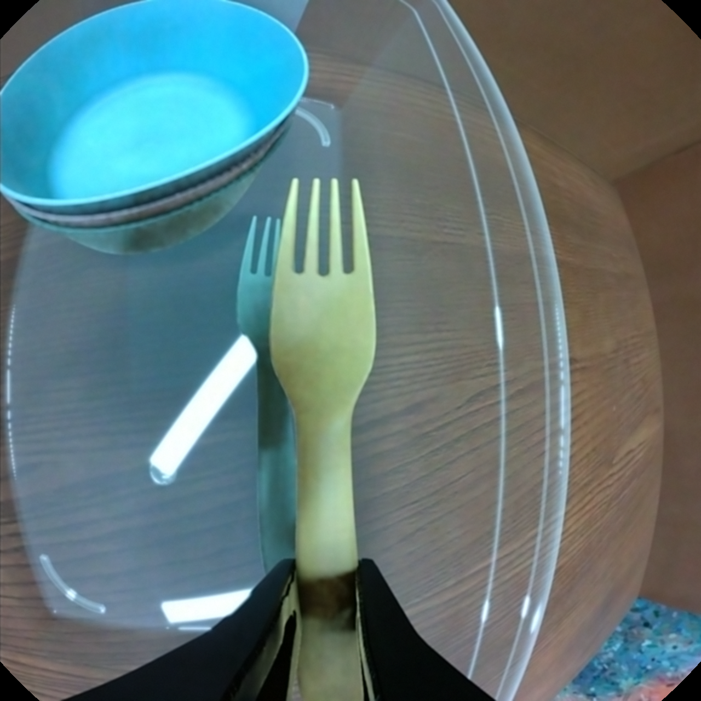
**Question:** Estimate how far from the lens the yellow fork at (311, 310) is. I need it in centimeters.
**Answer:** 7.8 cm.

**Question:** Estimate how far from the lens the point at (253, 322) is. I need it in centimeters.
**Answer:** 12.5 cm.

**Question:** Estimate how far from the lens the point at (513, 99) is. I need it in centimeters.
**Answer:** 22.9 cm.

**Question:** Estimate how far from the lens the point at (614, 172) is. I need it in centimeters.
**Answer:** 34.4 cm.

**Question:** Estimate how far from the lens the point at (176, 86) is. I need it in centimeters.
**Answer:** 10.3 cm.

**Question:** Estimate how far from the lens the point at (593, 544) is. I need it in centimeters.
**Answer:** 22.9 cm.

